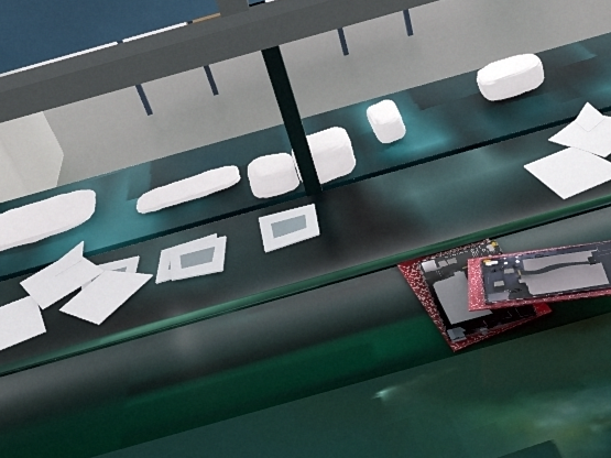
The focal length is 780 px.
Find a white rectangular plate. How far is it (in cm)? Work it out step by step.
Pixel: (195, 261)
Edges: (170, 263), (224, 253)
Span in pixels = √((224 − 170)² + (263 − 253)²) = 55 px
Real span ≈ 12.8 cm
Distance from the camera = focal length × real span / span in pixels = 780 × 12.8 / 55 = 181.5 cm
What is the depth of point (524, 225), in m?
1.61
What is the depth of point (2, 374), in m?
1.61
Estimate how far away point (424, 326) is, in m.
1.44
